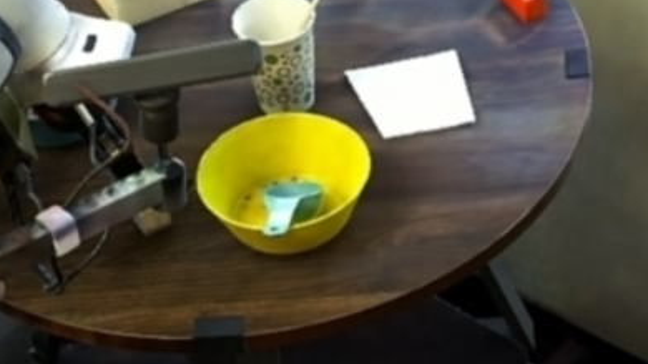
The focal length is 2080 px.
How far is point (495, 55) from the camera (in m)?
2.313
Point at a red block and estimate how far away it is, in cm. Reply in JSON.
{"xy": [525, 2], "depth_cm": 232.9}
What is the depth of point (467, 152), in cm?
219.8
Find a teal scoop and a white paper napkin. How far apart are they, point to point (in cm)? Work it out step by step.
Teal scoop: pixel (301, 193), depth ≈ 213.8 cm
White paper napkin: pixel (399, 88), depth ≈ 227.4 cm
Offset in the image plane ≈ 15.2 cm
Depth offset = 227.4 - 213.8 = 13.6 cm
Distance = √(offset in the image plane² + depth offset²) = √(15.2² + 13.6²) = 20.4 cm
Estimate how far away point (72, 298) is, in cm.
207.2
